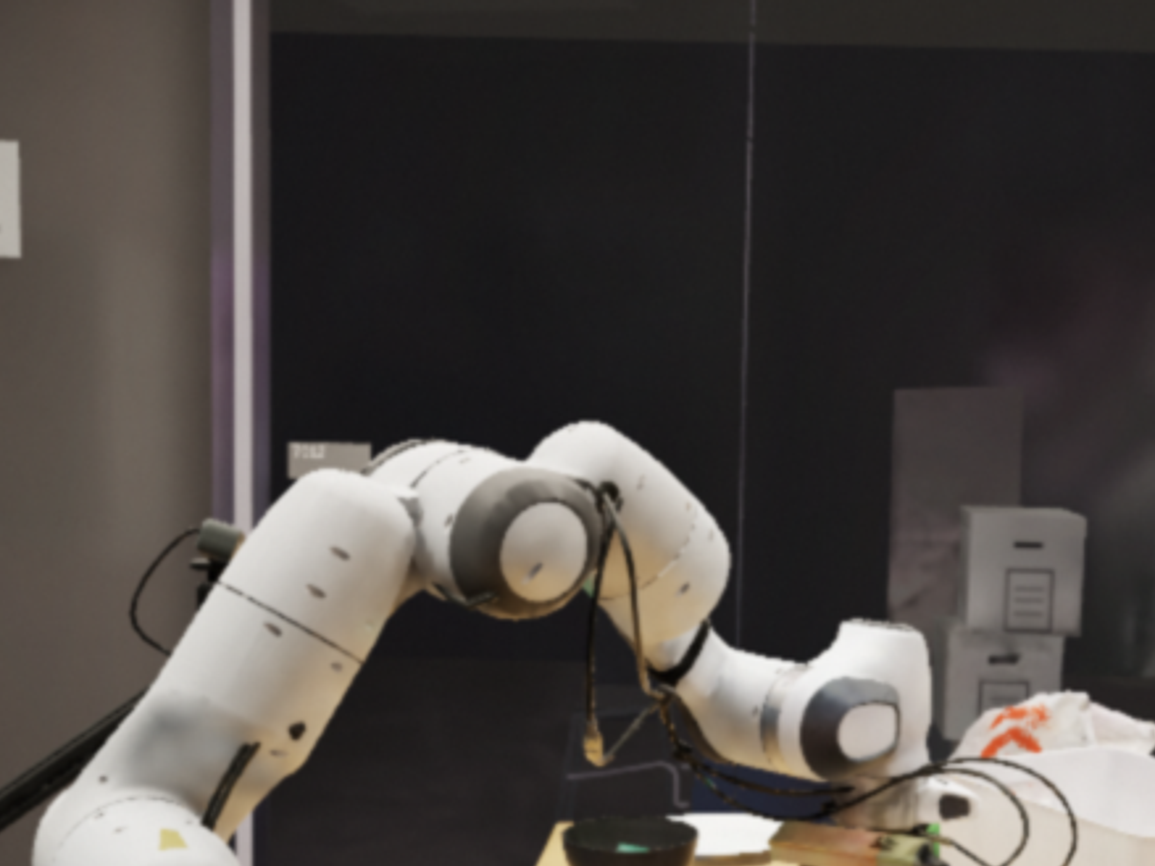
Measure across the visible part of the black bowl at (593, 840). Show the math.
True size: about 15.5 cm
Opposite edges: (566, 856), (693, 856)
Size in the image = 693 - 566 = 127 px
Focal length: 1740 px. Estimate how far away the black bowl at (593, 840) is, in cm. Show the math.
Depth = focal length * true size / size in the image = 1740 * 15.5 / 127 = 212.4 cm
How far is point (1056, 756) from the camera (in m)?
2.235
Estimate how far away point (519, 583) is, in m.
1.160
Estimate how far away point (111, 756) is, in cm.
114.7
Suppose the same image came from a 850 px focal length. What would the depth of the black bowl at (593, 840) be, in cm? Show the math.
Depth = focal length * true size / size in the image = 850 * 15.5 / 127 = 103.7 cm
